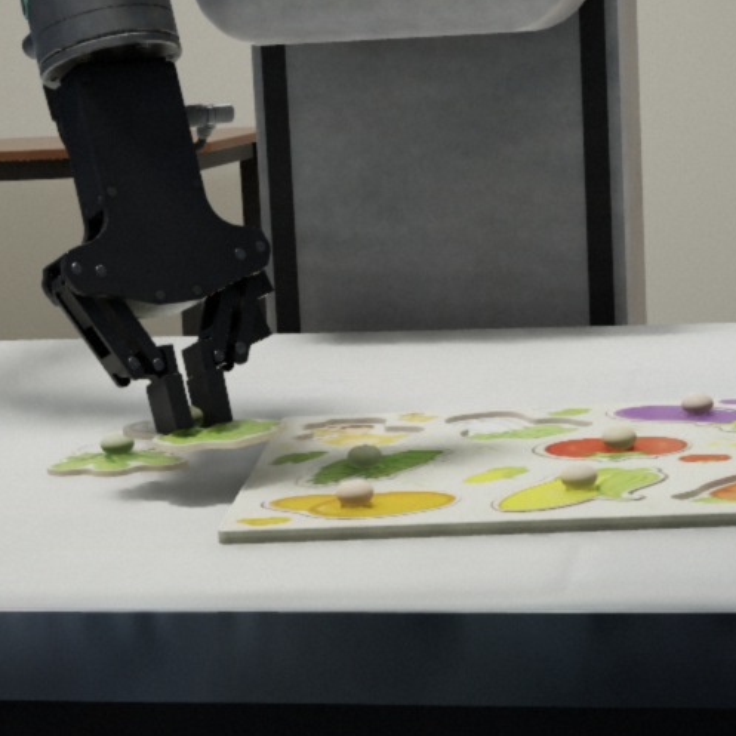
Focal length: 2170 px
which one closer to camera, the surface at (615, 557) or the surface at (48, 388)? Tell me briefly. Should be the surface at (615, 557).
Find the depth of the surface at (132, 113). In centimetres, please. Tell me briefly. About 83.7 centimetres.
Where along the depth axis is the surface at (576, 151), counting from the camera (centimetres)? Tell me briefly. Somewhere near 129.5 centimetres.
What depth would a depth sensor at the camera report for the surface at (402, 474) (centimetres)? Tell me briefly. 82.4 centimetres or so.
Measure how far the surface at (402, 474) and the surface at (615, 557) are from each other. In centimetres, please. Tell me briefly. Looks like 14.1 centimetres.
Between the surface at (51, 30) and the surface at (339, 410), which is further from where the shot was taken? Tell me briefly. The surface at (339, 410).
